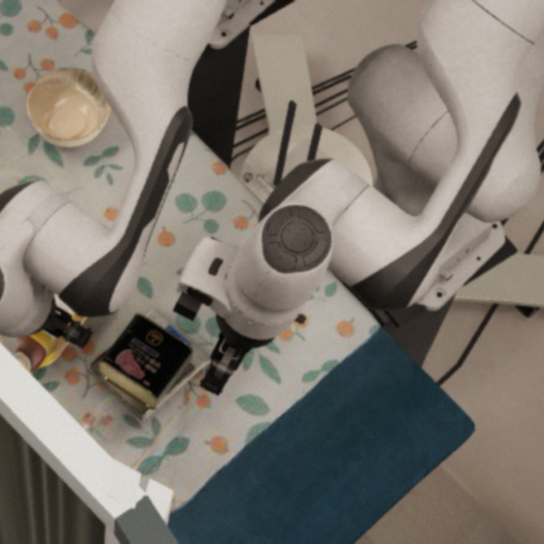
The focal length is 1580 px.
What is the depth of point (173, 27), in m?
1.657
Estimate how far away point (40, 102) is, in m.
2.249
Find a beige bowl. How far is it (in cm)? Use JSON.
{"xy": [73, 96], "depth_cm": 226.4}
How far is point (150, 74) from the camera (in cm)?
167.5
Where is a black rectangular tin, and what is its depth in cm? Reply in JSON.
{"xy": [144, 344], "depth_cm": 203.2}
